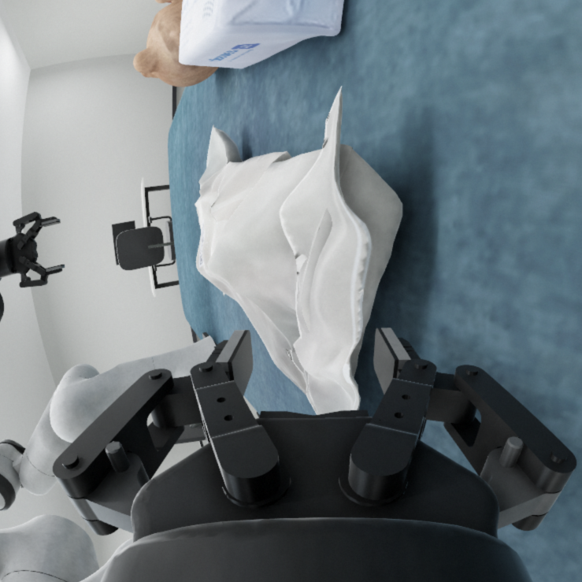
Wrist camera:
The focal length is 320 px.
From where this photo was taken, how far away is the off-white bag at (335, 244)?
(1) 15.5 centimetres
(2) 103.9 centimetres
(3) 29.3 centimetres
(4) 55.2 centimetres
1
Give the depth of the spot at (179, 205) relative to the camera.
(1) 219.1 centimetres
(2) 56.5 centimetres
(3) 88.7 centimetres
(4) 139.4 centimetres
3
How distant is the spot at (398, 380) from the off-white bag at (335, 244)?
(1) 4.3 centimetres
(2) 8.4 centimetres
2
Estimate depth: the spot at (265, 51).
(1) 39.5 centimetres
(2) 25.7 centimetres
2
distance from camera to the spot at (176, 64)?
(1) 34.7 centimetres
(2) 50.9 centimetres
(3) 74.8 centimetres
1
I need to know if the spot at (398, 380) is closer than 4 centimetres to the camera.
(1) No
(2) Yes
1
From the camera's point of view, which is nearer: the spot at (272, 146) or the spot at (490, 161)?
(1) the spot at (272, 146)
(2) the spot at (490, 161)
2
